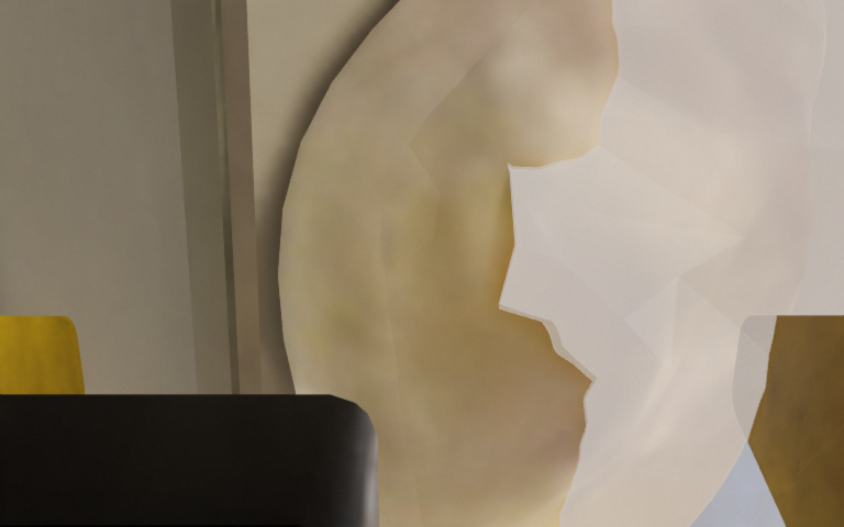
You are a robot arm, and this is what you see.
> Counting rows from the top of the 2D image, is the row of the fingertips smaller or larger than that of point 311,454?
The row number is smaller for the fingertips.
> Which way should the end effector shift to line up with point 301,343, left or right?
Looks like left.
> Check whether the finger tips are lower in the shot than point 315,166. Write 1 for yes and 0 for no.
1.
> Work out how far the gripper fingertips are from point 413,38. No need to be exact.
Estimated at 5 centimeters.
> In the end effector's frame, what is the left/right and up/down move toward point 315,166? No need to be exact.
Move the gripper 1 centimeter left and 3 centimeters up.
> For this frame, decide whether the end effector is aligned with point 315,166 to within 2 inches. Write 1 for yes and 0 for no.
1
